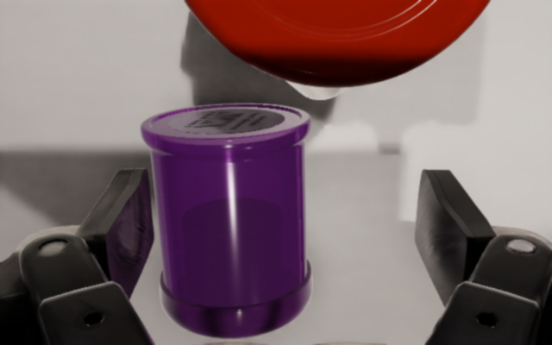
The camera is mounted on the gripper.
the purple container at (259, 201) rearward offset from point (493, 247) (inches)	1.6
point (119, 185) behind point (85, 230) (depth) (inches)	0.8
point (66, 231) vs point (469, 287) farther	point (66, 231)
point (241, 316) z distance from camera (inches)	5.8
